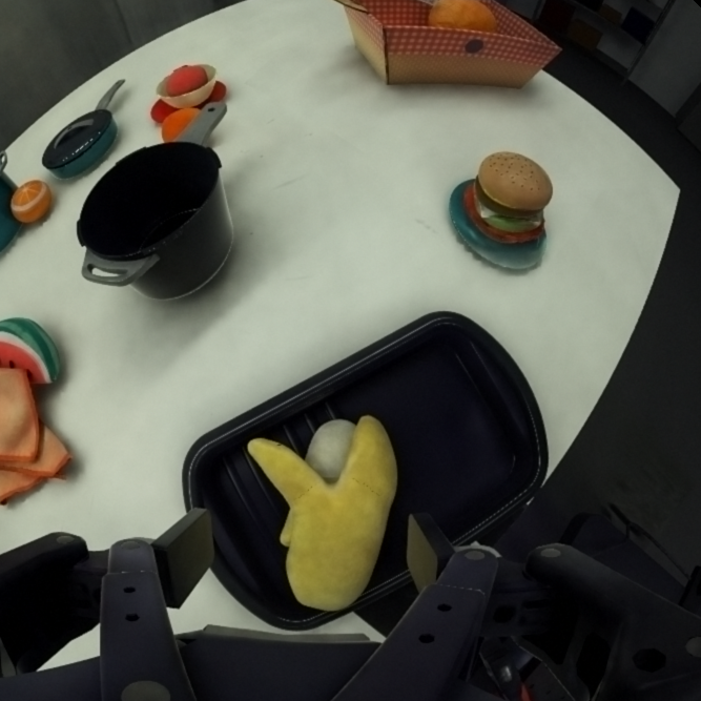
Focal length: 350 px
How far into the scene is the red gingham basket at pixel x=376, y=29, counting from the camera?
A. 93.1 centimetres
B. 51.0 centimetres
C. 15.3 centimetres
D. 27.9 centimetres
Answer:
D
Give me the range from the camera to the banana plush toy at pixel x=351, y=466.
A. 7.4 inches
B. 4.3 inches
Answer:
A
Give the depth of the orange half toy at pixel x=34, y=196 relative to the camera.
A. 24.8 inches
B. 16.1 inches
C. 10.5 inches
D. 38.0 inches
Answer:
C
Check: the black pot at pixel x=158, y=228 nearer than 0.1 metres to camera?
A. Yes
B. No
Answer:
B
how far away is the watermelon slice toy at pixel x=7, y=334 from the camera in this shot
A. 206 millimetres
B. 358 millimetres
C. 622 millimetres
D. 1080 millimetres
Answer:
A
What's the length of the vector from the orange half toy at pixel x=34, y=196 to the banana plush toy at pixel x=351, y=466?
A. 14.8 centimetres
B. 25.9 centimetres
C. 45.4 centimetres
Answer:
C
